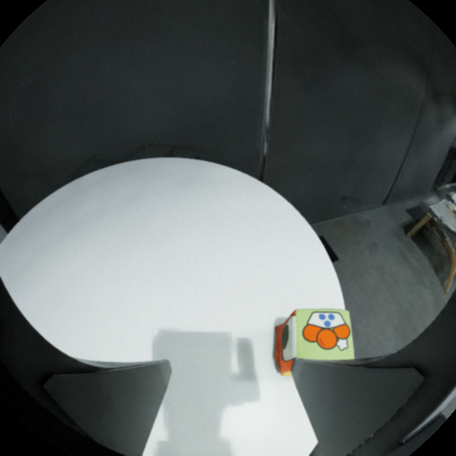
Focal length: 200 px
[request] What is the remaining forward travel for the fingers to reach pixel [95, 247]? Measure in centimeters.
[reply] Roughly 28.5 cm ahead of the tips.
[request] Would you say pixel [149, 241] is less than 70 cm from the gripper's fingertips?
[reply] Yes.
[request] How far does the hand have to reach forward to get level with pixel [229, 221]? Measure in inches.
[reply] 13.9 in.
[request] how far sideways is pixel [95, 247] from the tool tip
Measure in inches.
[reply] Maybe 11.7 in left.
